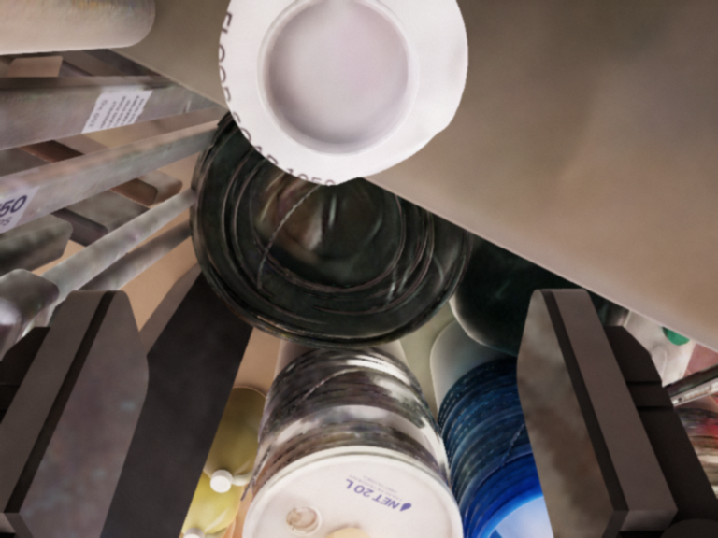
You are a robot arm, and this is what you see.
Any idea how far the pail at pixel [401, 370] is from the white bottle at pixel [341, 88]? In metres, please. -> about 0.996 meters
Please tell me the depth of the pail at pixel [401, 370] as seen from the camera. In metres, please. -> about 1.158 meters
I want to know how far the white bottle at pixel [341, 88] is from the camera. In metres, please. -> about 0.191 meters
